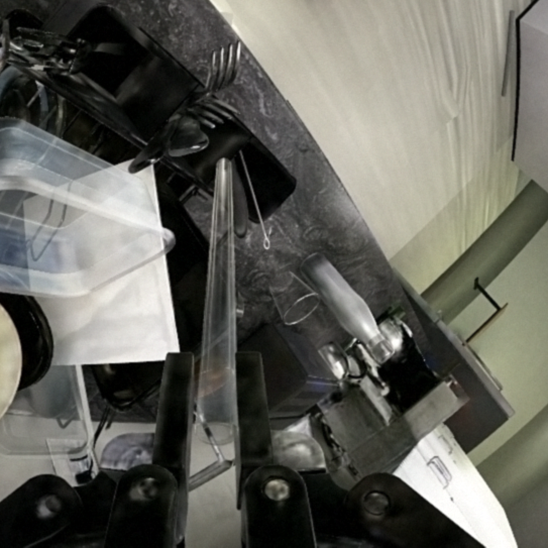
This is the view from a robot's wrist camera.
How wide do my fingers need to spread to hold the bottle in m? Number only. 0.063
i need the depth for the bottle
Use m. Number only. 0.766
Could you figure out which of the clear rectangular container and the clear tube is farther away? clear rectangular container
